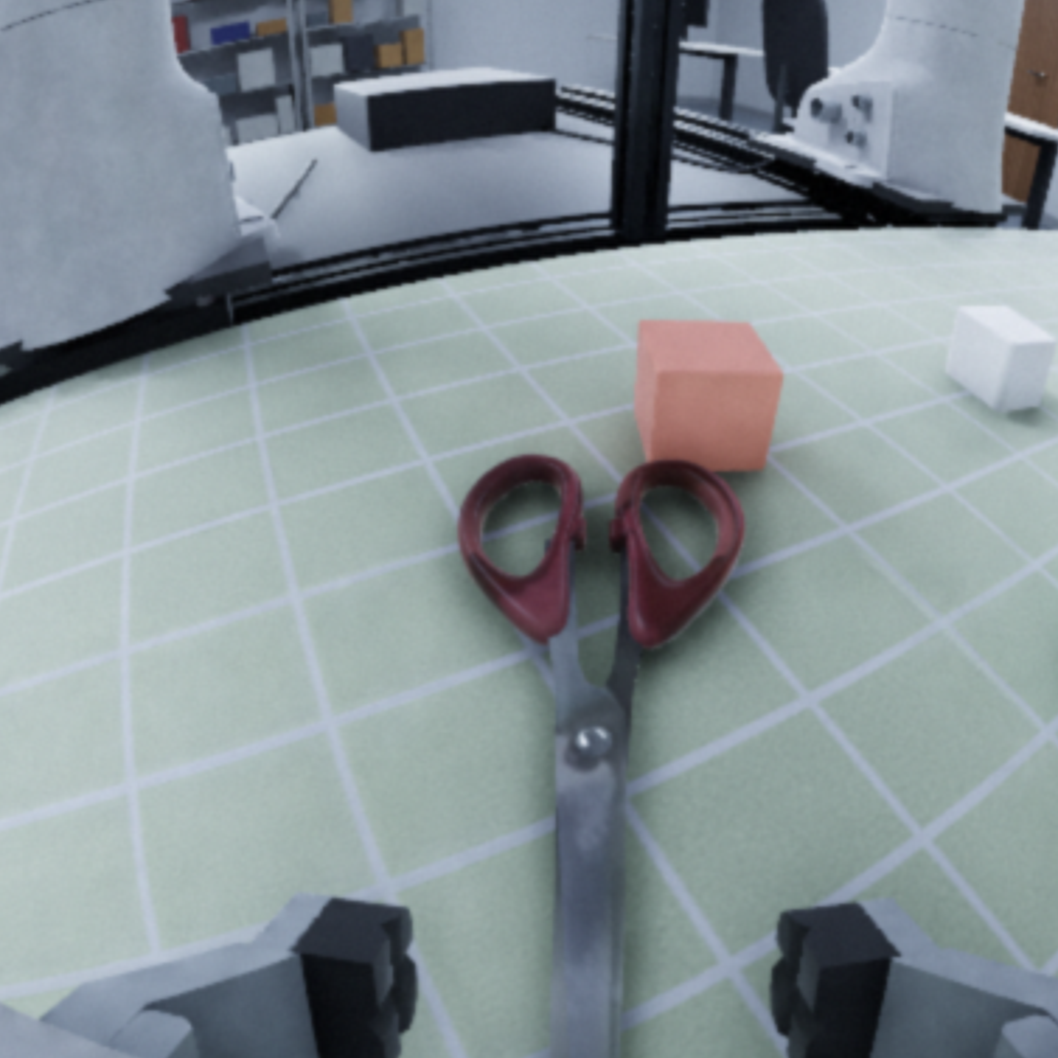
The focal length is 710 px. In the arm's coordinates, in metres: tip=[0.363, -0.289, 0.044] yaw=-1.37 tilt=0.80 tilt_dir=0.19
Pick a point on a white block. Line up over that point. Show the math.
White block: pixel (1011, 357)
Where the gripper would land: (590, 989)
Offset right in the image: about 0.153 m
Offset up in the image: about 0.190 m
Image right, in the arm's axes = (cos(yaw), sin(yaw)) = (cos(-1.37), sin(-1.37)) = (0.199, -0.980)
Image up, in the arm's axes = (-sin(yaw), cos(yaw)) = (0.980, 0.199)
Move = offset right * image right + offset up * image up = 0.153 * (0.199, -0.980) + 0.190 * (0.980, 0.199) = (0.217, -0.112) m
Goal = tip + move = (0.363, -0.289) + (0.217, -0.112) = (0.580, -0.401) m
Distance to move = sqrt(0.217^2 + (-0.112)^2) = 0.244 m
Lined up to begin with (within 0.02 m)? 0.244 >= 0.02, so no
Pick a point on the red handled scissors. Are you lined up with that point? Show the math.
Red handled scissors: pixel (649, 596)
Where the gripper would land: (590, 989)
Offset right in the image: about 0.012 m
Offset up in the image: about 0.082 m
Image right, in the arm's axes = (cos(yaw), sin(yaw)) = (cos(-1.37), sin(-1.37)) = (0.199, -0.980)
Image up, in the arm's axes = (-sin(yaw), cos(yaw)) = (0.980, 0.199)
Move = offset right * image right + offset up * image up = 0.012 * (0.199, -0.980) + 0.082 * (0.980, 0.199) = (0.083, 0.005) m
Goal = tip + move = (0.363, -0.289) + (0.083, 0.005) = (0.446, -0.284) m
Distance to move = sqrt(0.083^2 + 0.005^2) = 0.083 m
Lined up (within 0.02 m)? 0.083 >= 0.02, so no
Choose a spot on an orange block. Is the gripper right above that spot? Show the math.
Orange block: pixel (731, 385)
Where the gripper would land: (590, 989)
Offset right in the image: about 0.034 m
Offset up in the image: about 0.139 m
Image right, in the arm's axes = (cos(yaw), sin(yaw)) = (cos(-1.37), sin(-1.37)) = (0.199, -0.980)
Image up, in the arm's axes = (-sin(yaw), cos(yaw)) = (0.980, 0.199)
Move = offset right * image right + offset up * image up = 0.034 * (0.199, -0.980) + 0.139 * (0.980, 0.199) = (0.143, -0.006) m
Goal = tip + move = (0.363, -0.289) + (0.143, -0.006) = (0.506, -0.295) m
Distance to move = sqrt(0.143^2 + (-0.006)^2) = 0.143 m
Lined up (within 0.02 m)? 0.143 >= 0.02, so no
